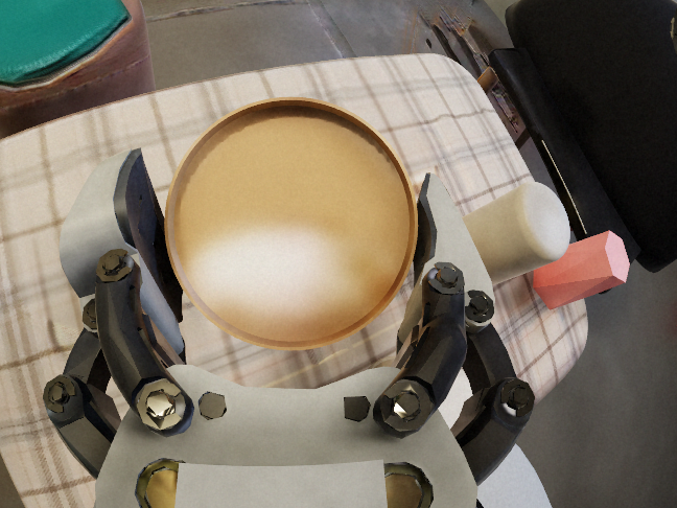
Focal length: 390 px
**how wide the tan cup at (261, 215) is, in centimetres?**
7.6

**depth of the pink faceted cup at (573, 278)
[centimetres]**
31.9

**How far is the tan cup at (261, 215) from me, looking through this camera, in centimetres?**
11.3

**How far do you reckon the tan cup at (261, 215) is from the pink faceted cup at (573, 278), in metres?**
0.361

